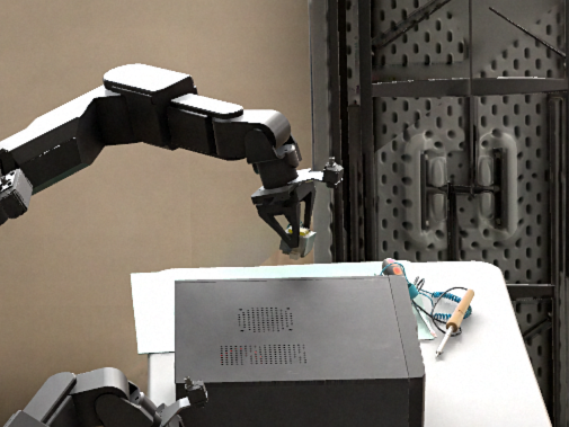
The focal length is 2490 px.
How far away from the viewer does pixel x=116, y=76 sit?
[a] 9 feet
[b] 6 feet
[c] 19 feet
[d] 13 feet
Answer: [d] 13 feet
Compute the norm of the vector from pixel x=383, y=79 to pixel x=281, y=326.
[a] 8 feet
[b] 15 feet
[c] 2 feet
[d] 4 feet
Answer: [d] 4 feet
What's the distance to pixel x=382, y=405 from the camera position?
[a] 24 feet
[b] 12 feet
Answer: [b] 12 feet
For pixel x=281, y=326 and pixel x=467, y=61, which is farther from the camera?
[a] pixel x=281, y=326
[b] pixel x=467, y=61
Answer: [b] pixel x=467, y=61
